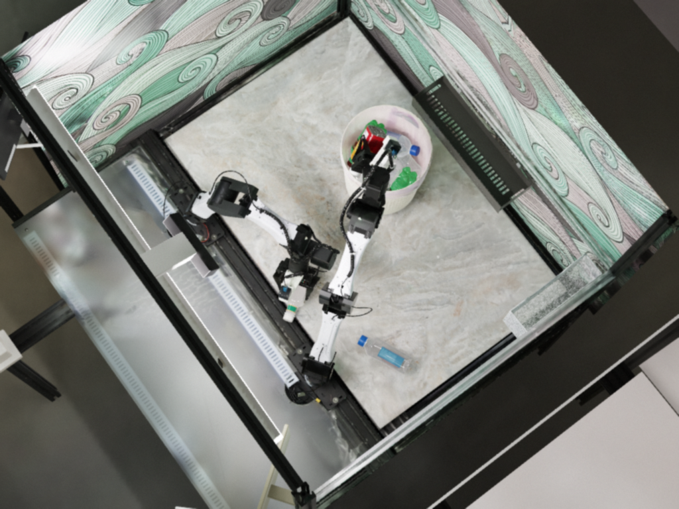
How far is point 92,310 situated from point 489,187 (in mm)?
1220

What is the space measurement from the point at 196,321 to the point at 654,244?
3.708 ft

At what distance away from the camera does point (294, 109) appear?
155.41 inches

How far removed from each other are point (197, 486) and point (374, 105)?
127.5 cm

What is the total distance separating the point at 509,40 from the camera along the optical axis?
3.12m

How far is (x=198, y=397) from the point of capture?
371.3 centimetres

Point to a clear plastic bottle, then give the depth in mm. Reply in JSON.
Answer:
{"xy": [390, 358], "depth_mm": 3698}

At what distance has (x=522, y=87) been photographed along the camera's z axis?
127.59 inches

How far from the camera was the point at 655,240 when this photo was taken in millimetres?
3075

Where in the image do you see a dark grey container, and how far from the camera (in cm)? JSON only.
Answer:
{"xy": [446, 96], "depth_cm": 359.2}

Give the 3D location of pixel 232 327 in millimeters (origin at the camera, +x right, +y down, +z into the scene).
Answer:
(-315, 214, 3767)

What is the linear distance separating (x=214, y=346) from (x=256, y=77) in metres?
1.36

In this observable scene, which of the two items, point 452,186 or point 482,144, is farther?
point 452,186

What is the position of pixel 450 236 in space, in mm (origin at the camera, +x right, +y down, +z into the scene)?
(334, -53, 3851)

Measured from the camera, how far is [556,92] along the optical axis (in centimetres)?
306.8

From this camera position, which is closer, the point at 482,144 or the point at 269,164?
the point at 482,144

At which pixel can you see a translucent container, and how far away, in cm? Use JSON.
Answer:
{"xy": [512, 311], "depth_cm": 336.4}

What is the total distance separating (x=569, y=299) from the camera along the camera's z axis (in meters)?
3.38

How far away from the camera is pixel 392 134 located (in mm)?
3738
